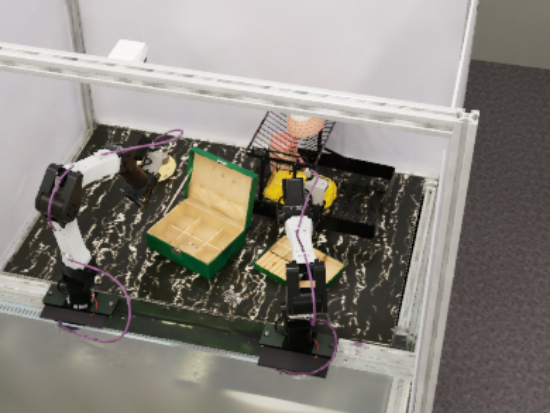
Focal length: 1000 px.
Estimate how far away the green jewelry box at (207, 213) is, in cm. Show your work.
Real size ~ 32.4 cm
Opposite edges: (181, 264), (234, 163)
Apparent size = sqrt((234 - 181)**2 + (264 - 163)**2) = 114 px
Distance = focal length * real size / apparent size = 1000 * 32.4 / 114 = 284.2 cm
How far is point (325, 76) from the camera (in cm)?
304.0
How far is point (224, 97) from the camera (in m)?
1.81
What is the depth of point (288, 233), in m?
2.41
